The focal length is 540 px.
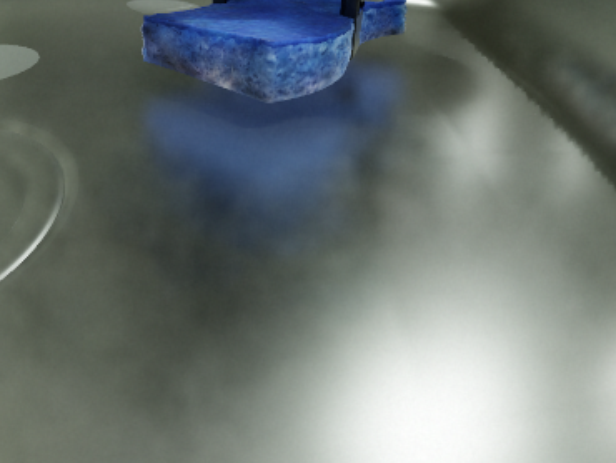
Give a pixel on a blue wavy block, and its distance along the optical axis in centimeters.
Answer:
[305,37], 17.7 centimeters

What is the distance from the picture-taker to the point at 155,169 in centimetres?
16.3

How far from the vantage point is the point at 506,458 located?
8.8cm

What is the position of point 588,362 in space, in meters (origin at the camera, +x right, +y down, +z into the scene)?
(0.062, 0.030, 0.106)

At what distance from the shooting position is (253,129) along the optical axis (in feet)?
0.611

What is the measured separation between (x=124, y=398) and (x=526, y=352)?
0.275ft

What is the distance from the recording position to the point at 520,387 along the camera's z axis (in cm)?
10.2

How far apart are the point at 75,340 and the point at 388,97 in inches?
6.20

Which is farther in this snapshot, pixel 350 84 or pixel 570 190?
pixel 350 84

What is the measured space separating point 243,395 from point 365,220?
6.4 centimetres

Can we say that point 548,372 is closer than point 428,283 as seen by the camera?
Yes

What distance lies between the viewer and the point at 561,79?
9.18 inches

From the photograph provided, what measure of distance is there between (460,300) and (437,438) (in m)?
0.039

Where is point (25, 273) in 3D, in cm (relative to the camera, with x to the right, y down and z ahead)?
(-7.0, 1.1, 12.1)

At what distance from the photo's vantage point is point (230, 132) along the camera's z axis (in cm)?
18.4

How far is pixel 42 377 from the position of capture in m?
0.097

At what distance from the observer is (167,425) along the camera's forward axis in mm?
92

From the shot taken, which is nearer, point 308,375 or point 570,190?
point 308,375
